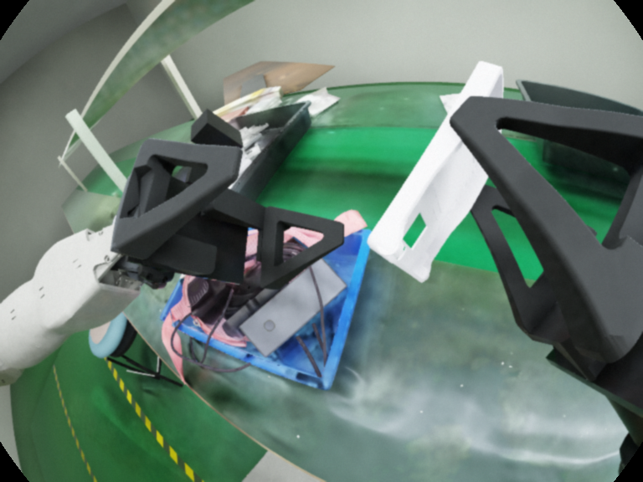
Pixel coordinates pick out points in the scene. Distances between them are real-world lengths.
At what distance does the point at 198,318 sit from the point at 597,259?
42.4 cm

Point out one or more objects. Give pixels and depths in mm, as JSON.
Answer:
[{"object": "white plastic casing", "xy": [452, 186], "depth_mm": 108}, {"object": "round blue seat", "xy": [109, 335], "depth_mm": 840}]

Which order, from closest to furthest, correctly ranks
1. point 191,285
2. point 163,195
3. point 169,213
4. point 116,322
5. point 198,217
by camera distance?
1. point 169,213
2. point 163,195
3. point 198,217
4. point 191,285
5. point 116,322

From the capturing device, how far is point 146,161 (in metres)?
0.112

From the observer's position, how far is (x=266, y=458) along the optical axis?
61.4cm

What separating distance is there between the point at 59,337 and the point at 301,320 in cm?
31.7

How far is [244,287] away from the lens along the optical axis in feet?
1.161

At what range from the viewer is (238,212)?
0.619ft

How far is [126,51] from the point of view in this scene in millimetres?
270

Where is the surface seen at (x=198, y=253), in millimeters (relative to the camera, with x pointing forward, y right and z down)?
(154, -78, 8)

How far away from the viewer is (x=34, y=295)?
0.165 metres

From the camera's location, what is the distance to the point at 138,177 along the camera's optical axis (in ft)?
0.383

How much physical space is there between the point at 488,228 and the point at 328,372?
0.670ft

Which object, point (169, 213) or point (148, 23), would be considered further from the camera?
point (148, 23)

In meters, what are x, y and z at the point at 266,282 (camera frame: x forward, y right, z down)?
(0.195, -0.042, 0.032)

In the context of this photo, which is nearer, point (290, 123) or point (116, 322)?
point (290, 123)

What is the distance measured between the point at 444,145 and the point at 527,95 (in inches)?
26.84

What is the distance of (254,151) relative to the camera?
742 millimetres
